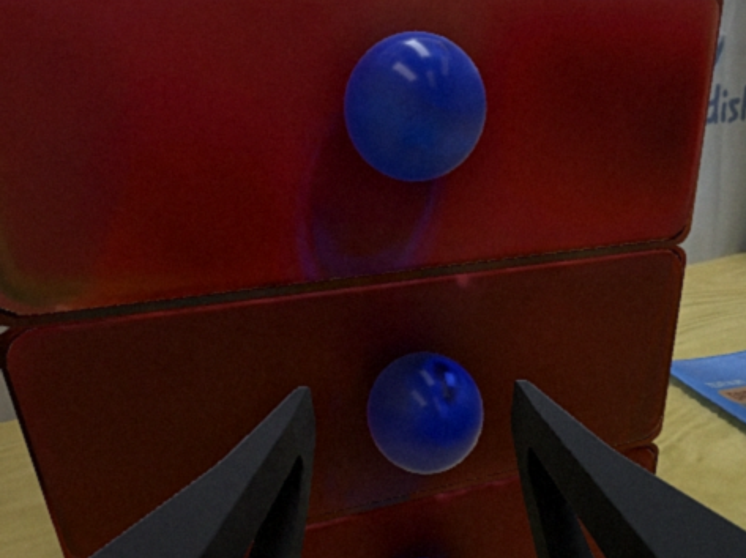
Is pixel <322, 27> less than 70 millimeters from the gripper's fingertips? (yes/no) No.
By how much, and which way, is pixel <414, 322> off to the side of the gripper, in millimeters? 1 millimeter to the right.
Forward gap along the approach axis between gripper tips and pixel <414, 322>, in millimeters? About 24 millimeters.
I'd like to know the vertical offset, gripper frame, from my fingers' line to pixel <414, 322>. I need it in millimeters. 7 millimeters up.
